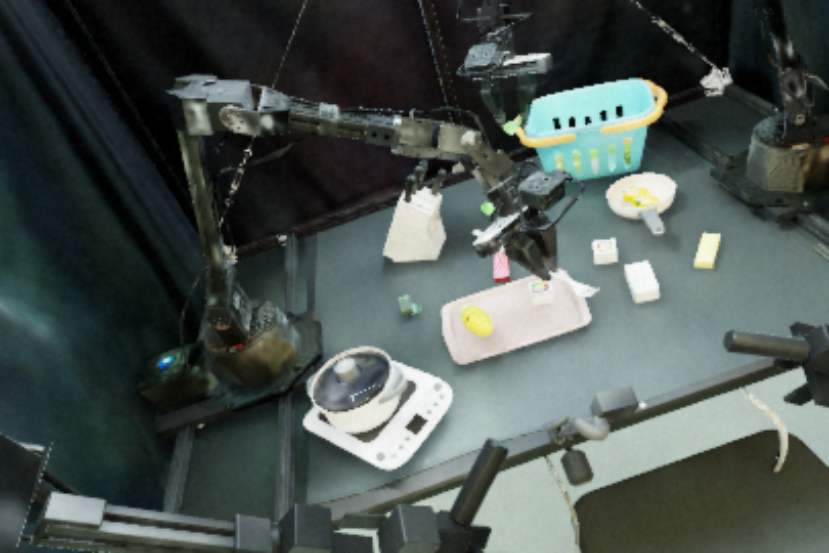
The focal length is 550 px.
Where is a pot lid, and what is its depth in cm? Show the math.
Location: (351, 379)
Edges: (324, 409), (380, 353)
Apparent size = sqrt((380 - 324)^2 + (409 - 353)^2) = 79 px
Physical size: about 10.7 cm
Distance = focal length * physical size / apparent size = 550 * 10.7 / 79 = 74.5 cm
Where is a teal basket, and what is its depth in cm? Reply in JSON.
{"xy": [559, 105], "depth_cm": 117.0}
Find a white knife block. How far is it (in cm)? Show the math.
Location: (406, 230)
Edges: (410, 259), (429, 191)
Apparent size = sqrt((429 - 410)^2 + (259 - 191)^2) = 71 px
Physical size: about 13.4 cm
Distance = focal length * physical size / apparent size = 550 * 13.4 / 71 = 103.8 cm
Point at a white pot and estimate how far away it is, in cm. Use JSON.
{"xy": [367, 420], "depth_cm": 73.6}
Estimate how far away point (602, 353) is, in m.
0.792
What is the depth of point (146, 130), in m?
1.066
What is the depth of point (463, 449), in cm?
73.2
